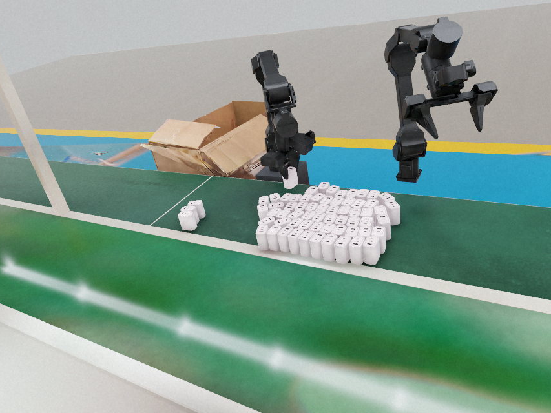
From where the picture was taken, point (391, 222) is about 1.146 metres away.
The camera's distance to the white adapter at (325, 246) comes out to 1.040 metres.
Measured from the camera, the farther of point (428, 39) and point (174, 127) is point (174, 127).
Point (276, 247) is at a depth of 1.129 metres.
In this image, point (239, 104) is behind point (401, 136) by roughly 0.921 metres.
